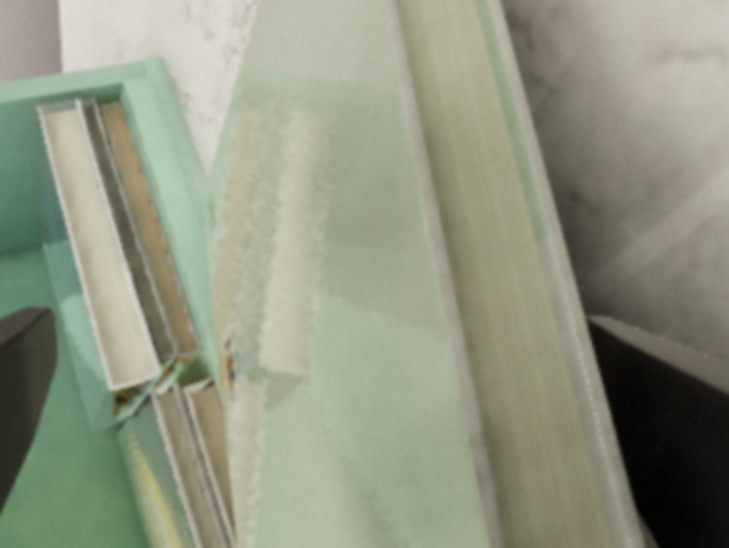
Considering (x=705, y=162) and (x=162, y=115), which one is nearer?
(x=705, y=162)

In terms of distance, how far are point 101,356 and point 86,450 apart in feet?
0.759

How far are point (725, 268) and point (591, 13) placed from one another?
5.1 centimetres

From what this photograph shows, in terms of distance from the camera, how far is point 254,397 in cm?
21.0

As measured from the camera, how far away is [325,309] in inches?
5.11

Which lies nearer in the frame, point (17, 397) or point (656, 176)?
point (17, 397)

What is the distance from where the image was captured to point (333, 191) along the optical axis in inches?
4.74

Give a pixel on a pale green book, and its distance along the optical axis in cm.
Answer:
(450, 546), 8.6 cm

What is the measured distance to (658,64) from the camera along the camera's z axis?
12.3cm

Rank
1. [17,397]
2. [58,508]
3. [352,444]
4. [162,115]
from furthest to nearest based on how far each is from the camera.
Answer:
[58,508], [162,115], [352,444], [17,397]

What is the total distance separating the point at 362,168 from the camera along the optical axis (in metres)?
0.106

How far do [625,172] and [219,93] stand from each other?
0.701 feet

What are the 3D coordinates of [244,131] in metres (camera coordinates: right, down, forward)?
(-0.037, -0.044, 0.199)

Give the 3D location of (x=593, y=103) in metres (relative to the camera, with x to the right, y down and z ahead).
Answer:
(0.043, -0.034, 0.136)

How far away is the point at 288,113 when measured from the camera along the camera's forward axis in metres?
0.147

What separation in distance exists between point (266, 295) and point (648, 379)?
10.5 cm

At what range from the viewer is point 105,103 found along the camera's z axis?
0.357 metres

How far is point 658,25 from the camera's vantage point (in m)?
0.121
